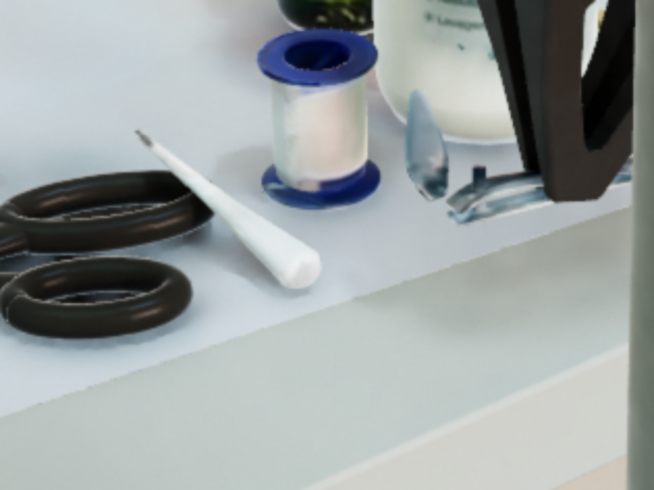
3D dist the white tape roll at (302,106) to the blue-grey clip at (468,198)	7 cm
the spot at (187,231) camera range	101 cm
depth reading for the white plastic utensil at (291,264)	98 cm
